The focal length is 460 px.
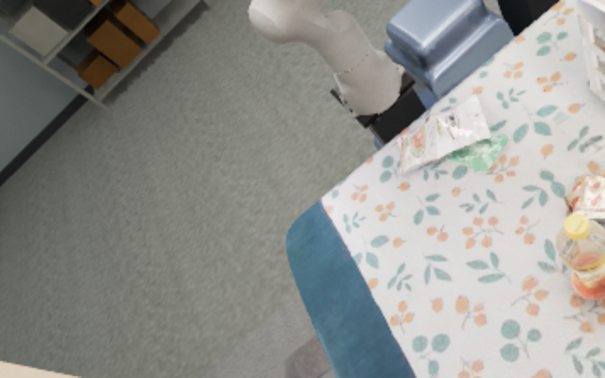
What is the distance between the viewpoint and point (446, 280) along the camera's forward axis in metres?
0.829

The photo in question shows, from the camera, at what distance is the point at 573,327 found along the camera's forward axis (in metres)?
0.651

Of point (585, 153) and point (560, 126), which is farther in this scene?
point (560, 126)

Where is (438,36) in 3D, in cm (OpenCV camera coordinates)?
(34.8, -38.2, 115.7)

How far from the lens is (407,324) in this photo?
2.734ft

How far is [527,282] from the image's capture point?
731 mm

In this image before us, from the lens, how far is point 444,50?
117.8cm

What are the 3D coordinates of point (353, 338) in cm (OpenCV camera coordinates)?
(10.5, 29.7, 89.2)

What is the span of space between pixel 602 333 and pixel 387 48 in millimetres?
1002

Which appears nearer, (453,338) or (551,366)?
(551,366)

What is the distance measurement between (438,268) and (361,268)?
175mm

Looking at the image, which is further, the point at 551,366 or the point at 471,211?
the point at 471,211

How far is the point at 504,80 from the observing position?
983 millimetres

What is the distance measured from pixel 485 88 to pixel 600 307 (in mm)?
549

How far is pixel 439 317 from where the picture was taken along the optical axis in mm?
800

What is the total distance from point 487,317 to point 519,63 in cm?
57.8

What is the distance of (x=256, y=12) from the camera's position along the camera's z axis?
3.112 feet
